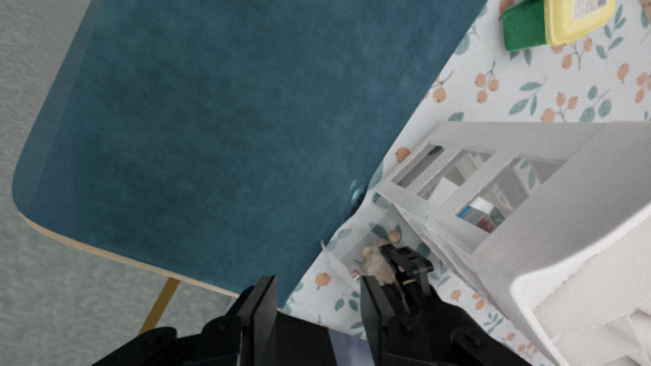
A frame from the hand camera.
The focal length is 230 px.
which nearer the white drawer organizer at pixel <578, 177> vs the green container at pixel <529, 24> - the white drawer organizer
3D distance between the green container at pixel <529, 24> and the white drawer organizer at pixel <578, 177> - 25.3 cm
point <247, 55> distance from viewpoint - 26.8 cm
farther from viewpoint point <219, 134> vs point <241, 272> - point <241, 272>
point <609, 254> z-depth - 18.9 cm
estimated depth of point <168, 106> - 26.4 cm
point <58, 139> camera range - 24.9 cm
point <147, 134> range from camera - 26.6 cm
